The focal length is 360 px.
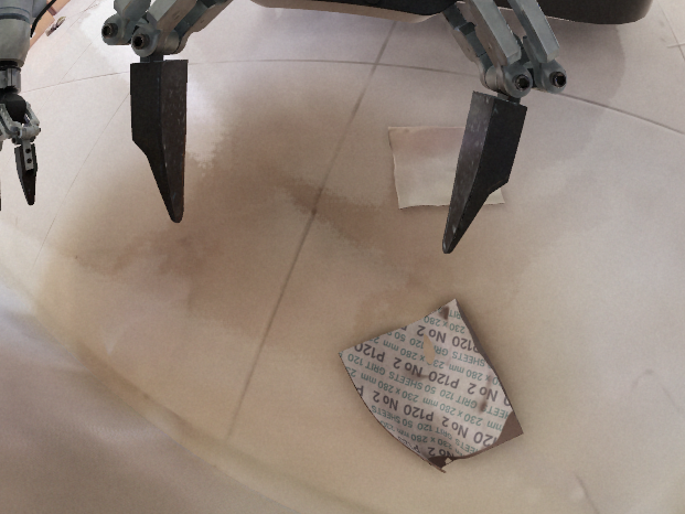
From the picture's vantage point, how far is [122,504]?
0.139 meters

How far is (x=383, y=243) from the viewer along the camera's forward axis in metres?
0.284

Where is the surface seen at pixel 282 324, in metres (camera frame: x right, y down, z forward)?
(-0.047, 0.054, 0.280)

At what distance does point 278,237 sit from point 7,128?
0.982 ft

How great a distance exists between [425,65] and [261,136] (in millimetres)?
191

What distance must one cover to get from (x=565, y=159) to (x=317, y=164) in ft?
0.752

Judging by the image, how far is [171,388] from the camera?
0.924 ft

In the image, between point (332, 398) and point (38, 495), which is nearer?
point (38, 495)

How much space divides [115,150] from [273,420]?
41.6 cm

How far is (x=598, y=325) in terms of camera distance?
0.220 metres

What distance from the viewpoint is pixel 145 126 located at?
0.099 m

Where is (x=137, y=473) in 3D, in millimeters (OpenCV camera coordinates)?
(-133, 144, 180)

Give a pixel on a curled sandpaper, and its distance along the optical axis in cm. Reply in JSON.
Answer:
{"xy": [460, 394], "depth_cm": 22.1}

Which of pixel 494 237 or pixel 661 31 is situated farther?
pixel 661 31

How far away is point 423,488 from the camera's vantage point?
0.701 feet

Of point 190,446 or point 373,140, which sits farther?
point 373,140

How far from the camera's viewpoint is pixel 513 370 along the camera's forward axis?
0.228 m

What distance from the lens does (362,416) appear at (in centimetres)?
24.2
